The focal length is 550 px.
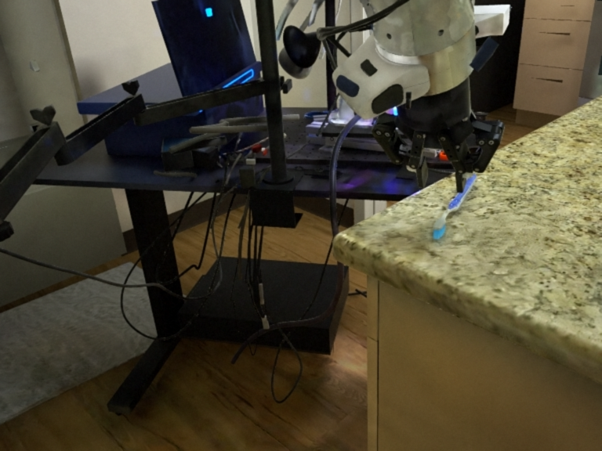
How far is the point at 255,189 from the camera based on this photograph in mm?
1078

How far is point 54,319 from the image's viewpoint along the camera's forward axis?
6.448 ft

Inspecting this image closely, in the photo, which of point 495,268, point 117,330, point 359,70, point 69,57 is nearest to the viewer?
point 359,70

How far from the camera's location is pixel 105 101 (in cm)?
122.0

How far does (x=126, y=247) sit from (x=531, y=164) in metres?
1.913

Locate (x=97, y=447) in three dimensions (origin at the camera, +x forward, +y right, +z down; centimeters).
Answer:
(144.5, -53.7, 58.6)

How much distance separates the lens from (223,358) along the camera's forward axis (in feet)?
5.681

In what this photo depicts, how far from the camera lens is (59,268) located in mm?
624

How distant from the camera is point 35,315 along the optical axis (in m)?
1.990

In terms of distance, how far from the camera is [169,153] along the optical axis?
118.9 cm

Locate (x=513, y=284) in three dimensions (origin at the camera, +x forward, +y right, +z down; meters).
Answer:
(0.540, 0.209, 0.058)

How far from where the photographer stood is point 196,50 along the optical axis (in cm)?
121.7

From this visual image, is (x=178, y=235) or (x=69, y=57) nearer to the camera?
(x=69, y=57)

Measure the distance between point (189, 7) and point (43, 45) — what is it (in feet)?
3.962

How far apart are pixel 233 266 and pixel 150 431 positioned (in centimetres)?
62.8

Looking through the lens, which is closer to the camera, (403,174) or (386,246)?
(386,246)

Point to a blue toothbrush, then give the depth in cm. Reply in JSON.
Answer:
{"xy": [451, 207], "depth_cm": 66.7}

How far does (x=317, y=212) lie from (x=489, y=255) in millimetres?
2015
